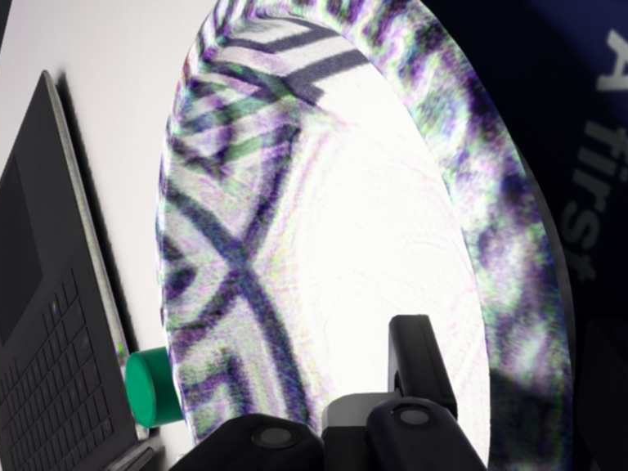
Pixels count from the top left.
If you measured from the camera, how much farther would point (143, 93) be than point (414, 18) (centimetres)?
31.1 cm

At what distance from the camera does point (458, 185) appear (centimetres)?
14.7 cm

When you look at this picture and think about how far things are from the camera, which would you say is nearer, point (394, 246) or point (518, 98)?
point (518, 98)

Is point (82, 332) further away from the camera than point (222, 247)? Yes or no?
yes

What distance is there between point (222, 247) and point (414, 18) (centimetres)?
11.6 cm

